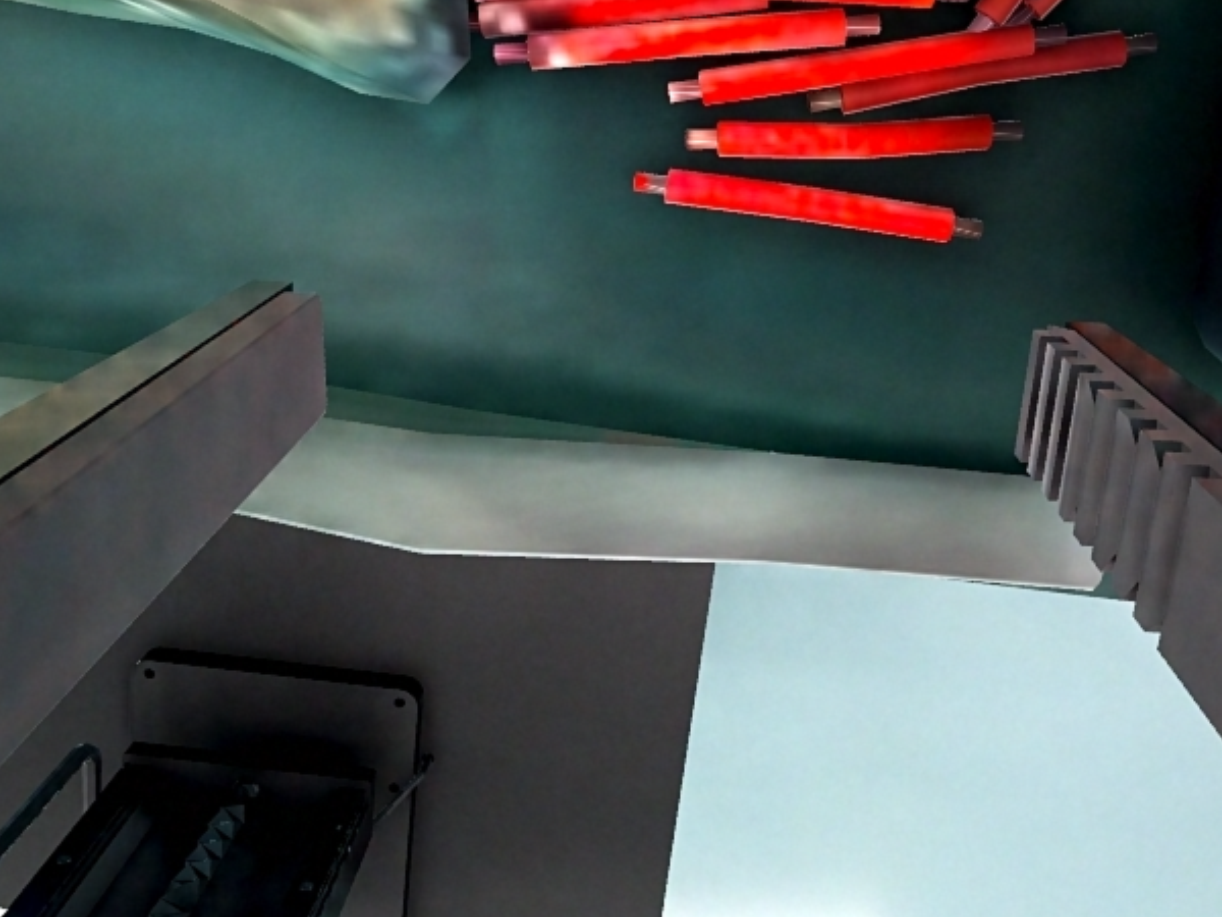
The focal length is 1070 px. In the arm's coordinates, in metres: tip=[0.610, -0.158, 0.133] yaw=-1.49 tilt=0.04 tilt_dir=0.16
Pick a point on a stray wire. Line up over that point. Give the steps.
Stray wire: at (787, 202)
Spot straight below the gripper: (685, 239)
Error right in the image ≈ 0.015 m
Error up in the image ≈ 0.007 m
Image right, in the arm's axes = (cos(yaw), sin(yaw)) = (cos(-1.49), sin(-1.49)) = (0.081, -0.997)
Image up, in the arm's axes = (-sin(yaw), cos(yaw)) = (0.997, 0.081)
Move = error right × image right + error up × image up = 0.015 × (0.081, -0.997) + 0.007 × (0.997, 0.081) = (0.008, -0.014) m
New position = tip + move = (0.610, -0.158) + (0.008, -0.014) = (0.618, -0.172) m
Distance to move = √(0.008² + (-0.014)²) = 0.016 m
Lined up already (within 0.02 m)? 0.016 < 0.02, so yes
